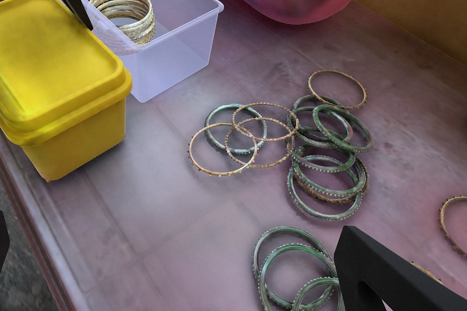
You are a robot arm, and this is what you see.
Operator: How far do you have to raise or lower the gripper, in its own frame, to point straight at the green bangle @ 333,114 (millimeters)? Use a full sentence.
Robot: For the arm to point straight at the green bangle @ 333,114, its up/down shift in the gripper's frame is 70 mm down.
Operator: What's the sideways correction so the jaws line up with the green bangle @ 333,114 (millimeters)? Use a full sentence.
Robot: Relative to the jaws, the side-to-side position of the green bangle @ 333,114 is 133 mm to the right.
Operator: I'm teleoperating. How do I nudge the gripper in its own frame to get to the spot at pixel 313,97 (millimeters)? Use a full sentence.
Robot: Measured from the fingertips in the gripper's own frame, the spot at pixel 313,97 lies 123 mm to the right, 65 mm down and 234 mm forward.
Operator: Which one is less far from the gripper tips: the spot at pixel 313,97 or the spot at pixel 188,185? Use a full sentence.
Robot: Of the two candidates, the spot at pixel 313,97 and the spot at pixel 188,185, the one nearest the TCP is the spot at pixel 188,185.
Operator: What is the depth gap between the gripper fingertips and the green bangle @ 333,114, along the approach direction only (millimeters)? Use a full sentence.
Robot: Along the gripper's pointing direction, the green bangle @ 333,114 lies ahead of the fingertips by 208 mm.
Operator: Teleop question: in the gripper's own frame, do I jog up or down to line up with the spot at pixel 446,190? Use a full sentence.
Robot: To aim directly at the spot at pixel 446,190, the end effector must shift, in its own frame, down.
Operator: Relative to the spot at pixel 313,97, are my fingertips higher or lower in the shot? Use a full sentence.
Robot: The fingertips are lower in the shot.
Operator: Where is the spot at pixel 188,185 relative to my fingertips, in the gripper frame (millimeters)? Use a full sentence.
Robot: The hand-frame displacement from the fingertips to the spot at pixel 188,185 is 4 mm to the right, 100 mm down and 146 mm forward.
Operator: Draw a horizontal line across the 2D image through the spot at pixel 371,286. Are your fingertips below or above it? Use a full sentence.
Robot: The fingertips appear above the spot at pixel 371,286 in the 2D image.
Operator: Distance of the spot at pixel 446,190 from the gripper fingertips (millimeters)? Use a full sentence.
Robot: Measured from the fingertips, the spot at pixel 446,190 is 278 mm away.
